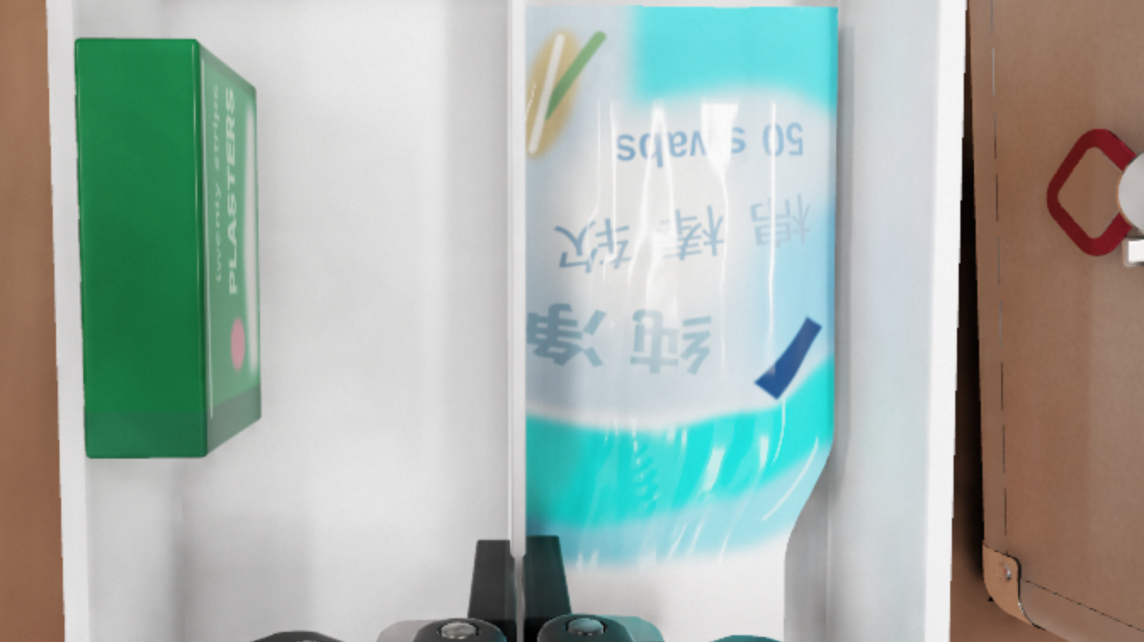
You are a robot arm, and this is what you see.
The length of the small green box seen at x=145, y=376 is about 0.064m.
